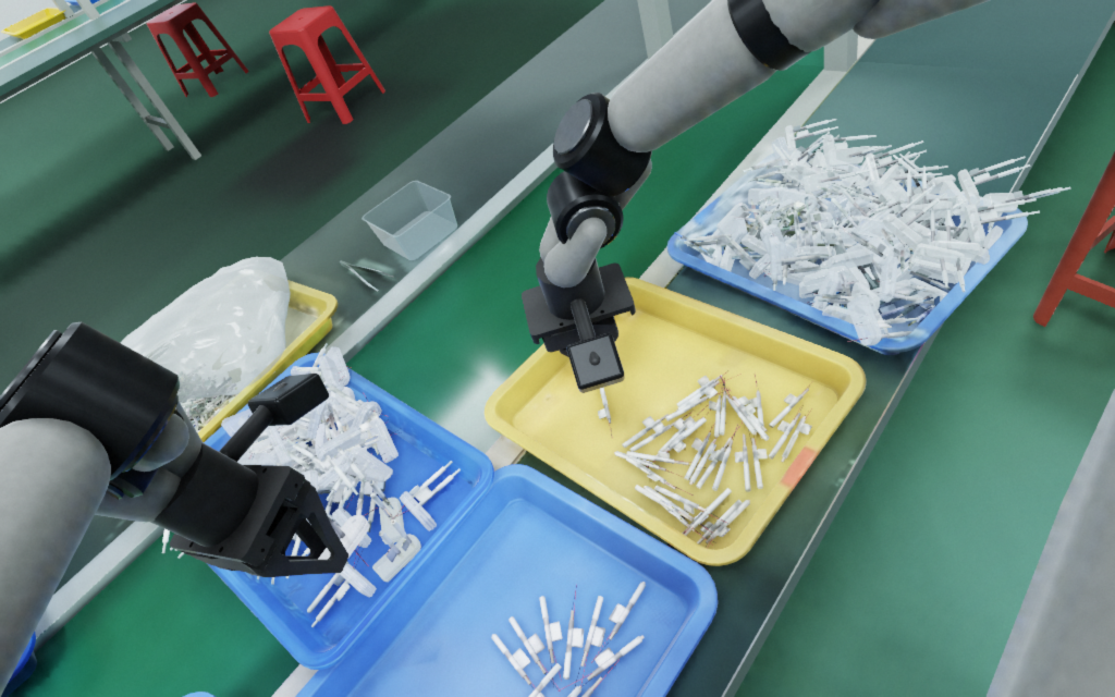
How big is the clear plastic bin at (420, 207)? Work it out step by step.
Real span ≈ 13.4 cm
Opposite edges: (382, 243), (446, 193)
Span in pixels = √((446 − 382)² + (243 − 193)²) = 81 px
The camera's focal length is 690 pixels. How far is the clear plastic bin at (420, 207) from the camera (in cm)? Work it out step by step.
Distance = focal length × real span / span in pixels = 690 × 13.4 / 81 = 114.1 cm
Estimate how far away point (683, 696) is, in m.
0.540
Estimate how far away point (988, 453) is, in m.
1.366
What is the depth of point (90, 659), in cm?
73.3
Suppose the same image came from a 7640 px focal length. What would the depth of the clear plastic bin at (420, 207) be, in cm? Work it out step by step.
Distance = focal length × real span / span in pixels = 7640 × 13.4 / 81 = 1263.9 cm
